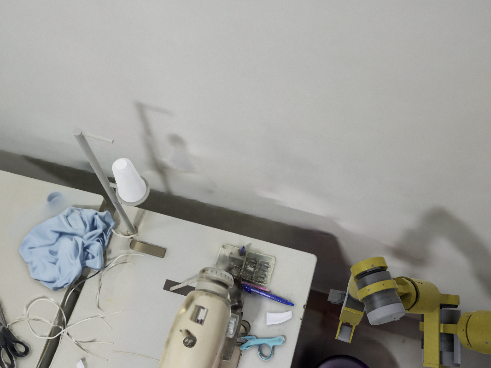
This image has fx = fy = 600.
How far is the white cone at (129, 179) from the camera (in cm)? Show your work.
Real size ≈ 5.2 cm
Edges: (116, 183), (139, 176)
Size in the image = √((139 − 116)² + (183 − 176)²) = 24 px
Depth = focal length × real size ÷ size in the image = 600 × 5.2 ÷ 24 = 130.0 cm
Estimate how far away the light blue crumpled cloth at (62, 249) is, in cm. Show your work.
Real size ≈ 25.3 cm
Edges: (28, 266), (116, 223)
Size in the image = √((116 − 28)² + (266 − 223)²) = 98 px
Depth = focal length × real size ÷ size in the image = 600 × 25.3 ÷ 98 = 154.9 cm
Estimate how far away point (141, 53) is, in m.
1.21
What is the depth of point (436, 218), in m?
1.47
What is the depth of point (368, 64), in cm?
103.2
